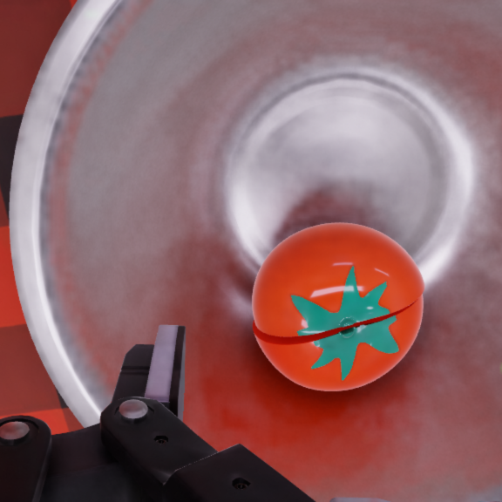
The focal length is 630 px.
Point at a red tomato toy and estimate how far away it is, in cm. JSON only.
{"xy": [284, 295], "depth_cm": 20.4}
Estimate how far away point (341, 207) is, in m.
0.235
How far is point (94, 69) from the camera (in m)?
0.156
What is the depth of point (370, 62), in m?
0.220
